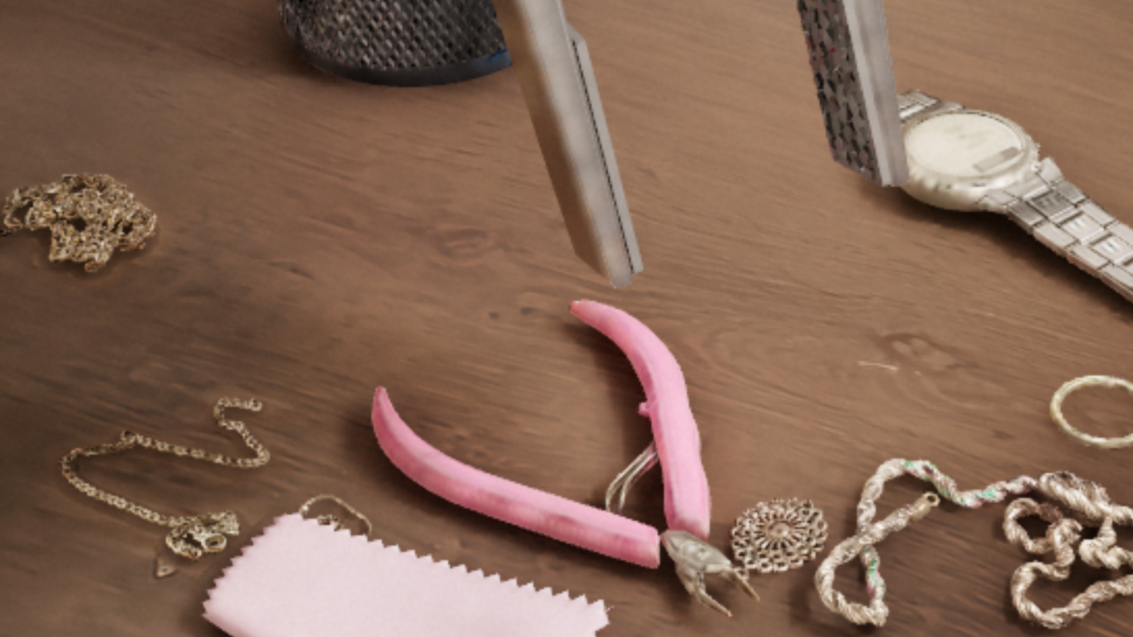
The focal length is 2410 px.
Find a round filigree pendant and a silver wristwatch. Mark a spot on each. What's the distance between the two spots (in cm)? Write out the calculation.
Round filigree pendant: at (772, 528), depth ≈ 51.1 cm
Silver wristwatch: at (938, 144), depth ≈ 61.3 cm
Difference across the image ≈ 9.4 cm
Depth difference = 61.3 - 51.1 = 10.2 cm
Distance = sqrt(difference across the image^2 + depth difference^2) = sqrt(9.4^2 + 10.2^2) = 13.9 cm
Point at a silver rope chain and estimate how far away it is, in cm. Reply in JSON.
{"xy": [1059, 617], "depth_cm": 48.9}
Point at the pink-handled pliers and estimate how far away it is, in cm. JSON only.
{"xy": [511, 507], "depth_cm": 51.3}
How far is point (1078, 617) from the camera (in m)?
0.490
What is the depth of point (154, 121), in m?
0.649
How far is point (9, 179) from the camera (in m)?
0.628
